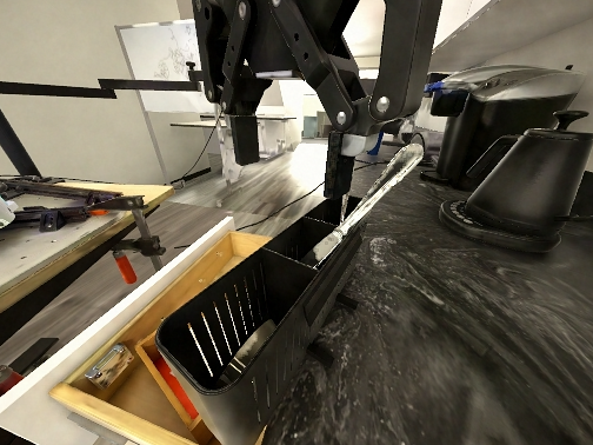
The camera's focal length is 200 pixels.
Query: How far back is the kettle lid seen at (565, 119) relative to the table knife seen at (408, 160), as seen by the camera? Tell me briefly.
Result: Just about 12.8 centimeters.
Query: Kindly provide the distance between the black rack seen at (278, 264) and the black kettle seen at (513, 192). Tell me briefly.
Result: It's about 44.6 centimeters.
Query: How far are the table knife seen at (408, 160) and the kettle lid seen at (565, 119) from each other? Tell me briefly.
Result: Around 36.8 centimeters, point to point.
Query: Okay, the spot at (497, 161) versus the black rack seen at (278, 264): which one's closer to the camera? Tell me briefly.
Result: The closer one is the black rack seen at (278, 264).
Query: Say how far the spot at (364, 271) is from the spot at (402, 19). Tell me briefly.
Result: About 29.2 centimeters, straight-line.
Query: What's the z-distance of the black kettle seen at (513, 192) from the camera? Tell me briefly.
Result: Around 34.4 centimeters.
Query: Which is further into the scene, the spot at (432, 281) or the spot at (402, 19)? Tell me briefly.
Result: The spot at (432, 281) is the more distant one.
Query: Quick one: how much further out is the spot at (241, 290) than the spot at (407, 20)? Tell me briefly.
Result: Looks like 10.3 centimeters.
